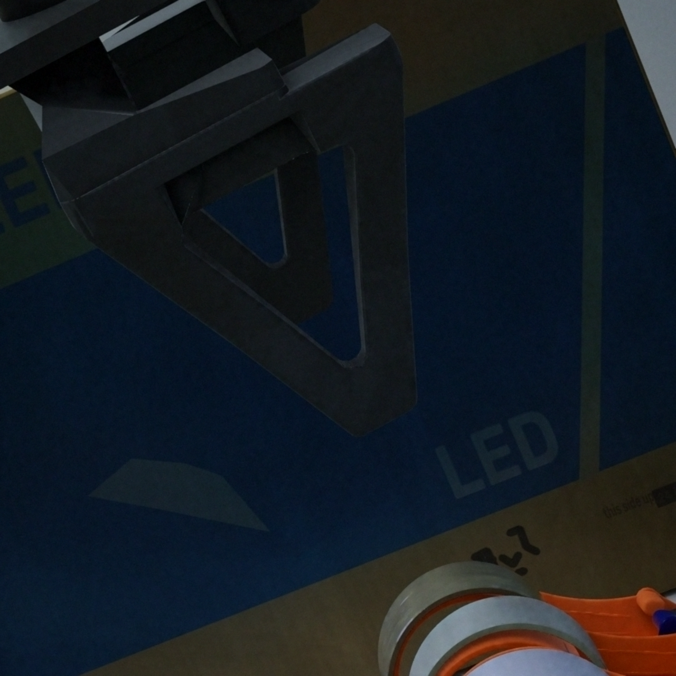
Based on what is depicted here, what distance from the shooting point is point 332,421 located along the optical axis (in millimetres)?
1134

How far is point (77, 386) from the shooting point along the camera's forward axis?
1.135 meters

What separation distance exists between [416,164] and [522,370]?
0.125 meters

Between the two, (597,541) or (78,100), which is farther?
(597,541)

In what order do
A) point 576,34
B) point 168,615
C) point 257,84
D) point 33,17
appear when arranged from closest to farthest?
point 257,84 < point 33,17 < point 576,34 < point 168,615

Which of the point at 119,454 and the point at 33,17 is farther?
the point at 119,454

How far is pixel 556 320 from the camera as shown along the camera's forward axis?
3.658 ft

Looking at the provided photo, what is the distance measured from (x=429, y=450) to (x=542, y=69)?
21.4 centimetres

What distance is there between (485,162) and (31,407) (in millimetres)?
280

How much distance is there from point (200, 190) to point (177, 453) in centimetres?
76.1

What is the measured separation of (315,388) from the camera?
411 mm

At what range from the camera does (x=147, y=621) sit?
3.827 ft

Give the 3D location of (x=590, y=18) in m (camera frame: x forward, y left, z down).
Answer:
(1.075, -0.130, -0.165)

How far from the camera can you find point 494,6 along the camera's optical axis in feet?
3.529

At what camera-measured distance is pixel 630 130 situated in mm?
1088

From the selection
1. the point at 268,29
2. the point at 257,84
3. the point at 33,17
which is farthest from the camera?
the point at 268,29

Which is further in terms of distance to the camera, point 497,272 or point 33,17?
point 497,272

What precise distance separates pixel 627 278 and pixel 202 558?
280mm

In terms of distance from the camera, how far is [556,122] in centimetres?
108.9

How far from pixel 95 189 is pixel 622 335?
0.766 metres

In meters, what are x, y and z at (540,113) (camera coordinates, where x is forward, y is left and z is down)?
(1.088, -0.105, -0.117)

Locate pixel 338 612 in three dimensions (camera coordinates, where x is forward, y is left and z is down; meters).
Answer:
(1.161, 0.000, 0.153)

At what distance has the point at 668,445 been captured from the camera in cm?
112.9
